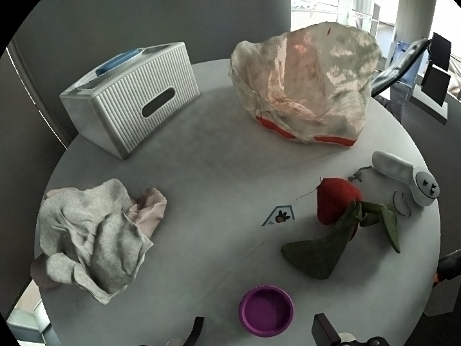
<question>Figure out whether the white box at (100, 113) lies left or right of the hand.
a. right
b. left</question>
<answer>b. left</answer>
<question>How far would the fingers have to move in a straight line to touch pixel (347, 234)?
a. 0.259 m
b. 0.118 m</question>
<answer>b. 0.118 m</answer>
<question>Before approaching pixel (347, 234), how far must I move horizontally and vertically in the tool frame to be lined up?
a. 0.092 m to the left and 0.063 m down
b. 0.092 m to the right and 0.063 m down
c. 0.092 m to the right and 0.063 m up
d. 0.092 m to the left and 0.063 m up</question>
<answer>c. 0.092 m to the right and 0.063 m up</answer>
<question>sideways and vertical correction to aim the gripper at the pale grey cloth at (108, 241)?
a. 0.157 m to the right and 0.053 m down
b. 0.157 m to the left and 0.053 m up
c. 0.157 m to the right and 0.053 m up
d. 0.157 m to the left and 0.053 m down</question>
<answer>b. 0.157 m to the left and 0.053 m up</answer>
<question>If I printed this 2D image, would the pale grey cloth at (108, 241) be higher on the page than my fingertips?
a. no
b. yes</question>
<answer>b. yes</answer>
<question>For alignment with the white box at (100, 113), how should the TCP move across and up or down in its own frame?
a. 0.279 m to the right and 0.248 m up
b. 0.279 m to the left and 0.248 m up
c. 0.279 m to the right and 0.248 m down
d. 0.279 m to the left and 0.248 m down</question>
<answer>b. 0.279 m to the left and 0.248 m up</answer>
